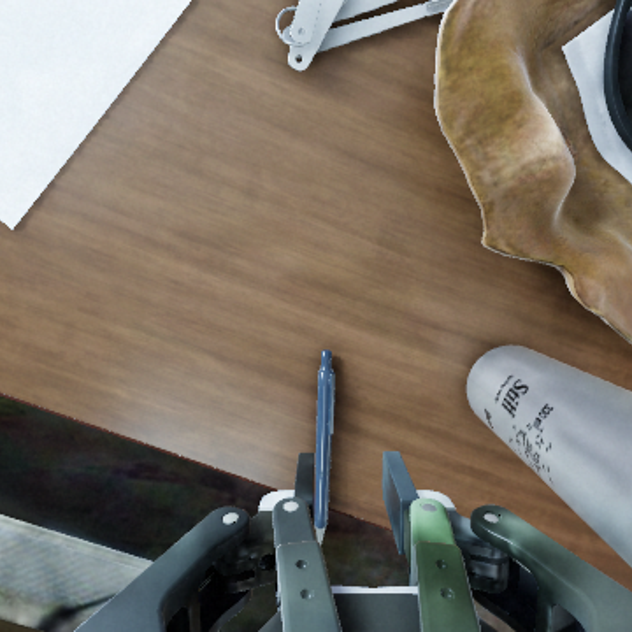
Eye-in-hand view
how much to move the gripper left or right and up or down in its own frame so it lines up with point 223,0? Left by 2.7 inches; up by 9.7 inches
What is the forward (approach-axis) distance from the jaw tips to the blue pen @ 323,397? 3.3 inches
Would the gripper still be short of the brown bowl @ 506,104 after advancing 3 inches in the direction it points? Nope
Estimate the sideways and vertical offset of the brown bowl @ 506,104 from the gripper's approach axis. Right by 3.0 inches; up by 6.6 inches
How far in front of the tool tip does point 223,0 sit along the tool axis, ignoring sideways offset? 3.5 inches
